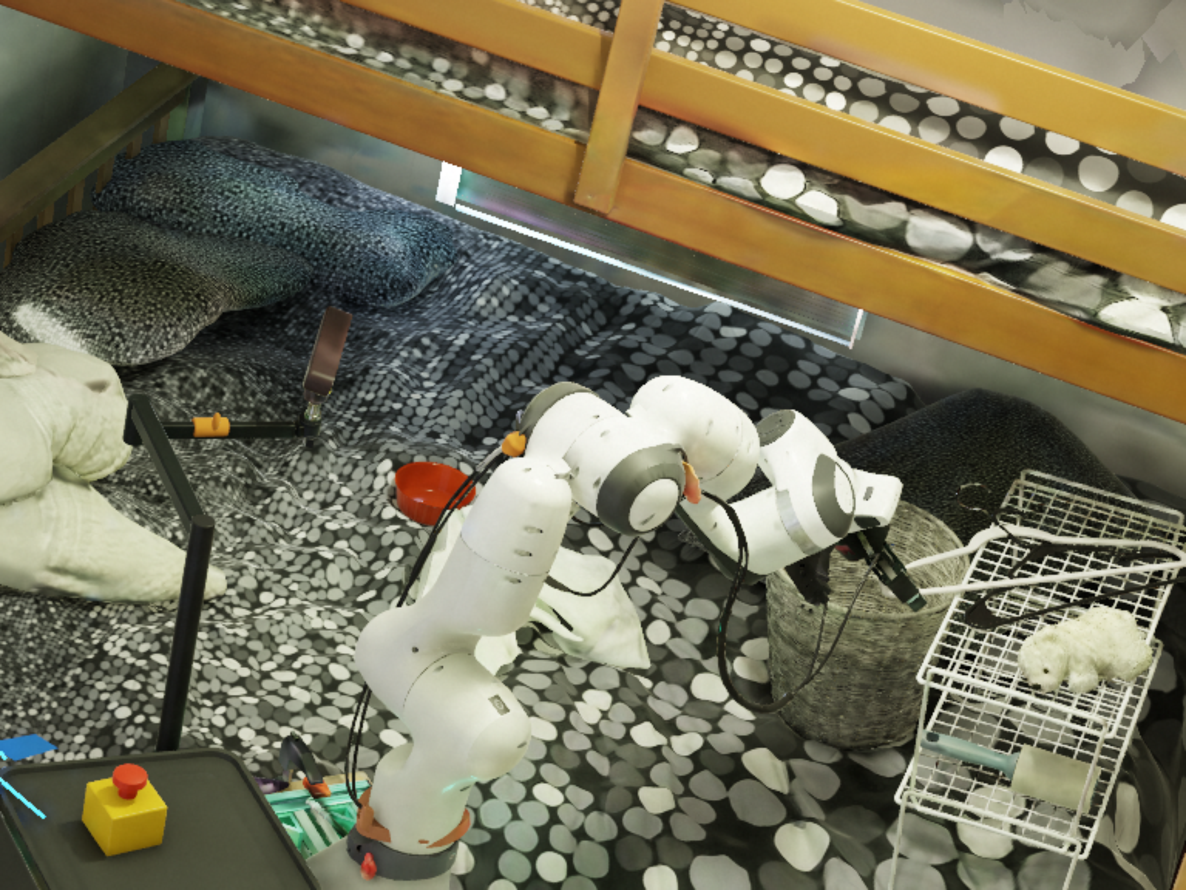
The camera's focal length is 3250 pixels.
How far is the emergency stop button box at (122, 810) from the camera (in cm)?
361.6
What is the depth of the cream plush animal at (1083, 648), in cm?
406.2
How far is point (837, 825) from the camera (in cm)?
429.6
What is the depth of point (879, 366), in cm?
546.2
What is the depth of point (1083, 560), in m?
4.85
